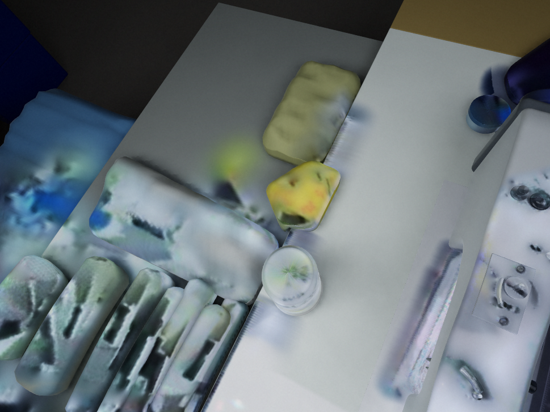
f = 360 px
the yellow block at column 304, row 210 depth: 68.0 centimetres
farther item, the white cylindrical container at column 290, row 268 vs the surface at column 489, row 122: the surface at column 489, row 122
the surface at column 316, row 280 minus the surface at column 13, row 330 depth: -17.5 centimetres
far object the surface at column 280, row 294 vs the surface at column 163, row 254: the surface at column 163, row 254
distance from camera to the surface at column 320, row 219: 70.4 centimetres
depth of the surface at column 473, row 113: 72.3 centimetres
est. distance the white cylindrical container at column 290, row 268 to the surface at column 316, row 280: 4.2 centimetres
